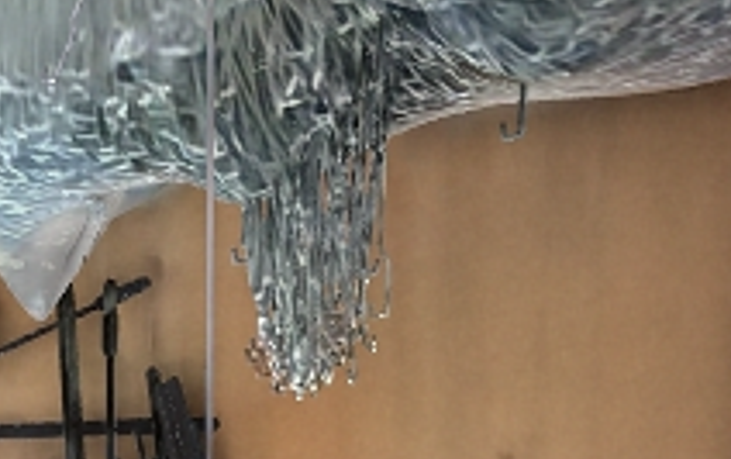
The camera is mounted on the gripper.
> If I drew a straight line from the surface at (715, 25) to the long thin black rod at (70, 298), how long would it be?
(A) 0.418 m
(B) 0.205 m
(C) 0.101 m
(B)
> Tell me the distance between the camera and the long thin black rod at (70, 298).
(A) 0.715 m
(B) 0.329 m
(B)
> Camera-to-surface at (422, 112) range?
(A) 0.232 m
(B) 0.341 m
(A)
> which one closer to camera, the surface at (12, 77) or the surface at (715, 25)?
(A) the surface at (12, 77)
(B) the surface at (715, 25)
(B)
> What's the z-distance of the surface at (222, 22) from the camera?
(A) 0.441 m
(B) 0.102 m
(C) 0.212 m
(C)
